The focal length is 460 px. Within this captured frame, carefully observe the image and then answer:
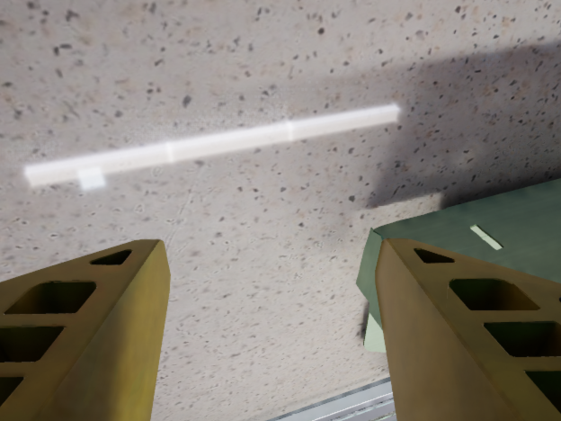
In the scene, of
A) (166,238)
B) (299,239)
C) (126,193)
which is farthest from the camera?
(299,239)

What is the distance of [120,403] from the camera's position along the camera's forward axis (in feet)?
0.23

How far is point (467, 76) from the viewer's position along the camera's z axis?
0.20 metres

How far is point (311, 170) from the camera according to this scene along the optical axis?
0.20 m

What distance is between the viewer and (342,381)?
0.35 metres

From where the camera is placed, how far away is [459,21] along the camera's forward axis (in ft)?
0.59

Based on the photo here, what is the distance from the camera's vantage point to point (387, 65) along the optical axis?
18.1cm

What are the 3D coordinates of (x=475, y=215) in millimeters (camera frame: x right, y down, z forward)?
(99, 3, 232)

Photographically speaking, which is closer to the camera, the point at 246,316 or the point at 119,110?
the point at 119,110

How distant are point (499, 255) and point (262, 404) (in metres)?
0.20

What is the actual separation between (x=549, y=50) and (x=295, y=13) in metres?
0.13

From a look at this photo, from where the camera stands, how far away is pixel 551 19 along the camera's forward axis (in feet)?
0.64

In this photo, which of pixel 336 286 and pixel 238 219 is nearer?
pixel 238 219

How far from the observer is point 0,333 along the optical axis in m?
0.06

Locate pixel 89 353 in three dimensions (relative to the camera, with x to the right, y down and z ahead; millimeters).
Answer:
(-25, 19, 59)

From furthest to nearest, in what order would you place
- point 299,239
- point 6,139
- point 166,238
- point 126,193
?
1. point 299,239
2. point 166,238
3. point 126,193
4. point 6,139

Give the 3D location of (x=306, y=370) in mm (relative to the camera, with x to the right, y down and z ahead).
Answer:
(18, 111, 315)

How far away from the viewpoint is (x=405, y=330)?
0.269 feet

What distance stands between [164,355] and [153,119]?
0.473ft

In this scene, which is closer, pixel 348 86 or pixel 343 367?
pixel 348 86

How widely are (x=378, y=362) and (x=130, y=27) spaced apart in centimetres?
29.4

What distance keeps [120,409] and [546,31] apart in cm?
21.8
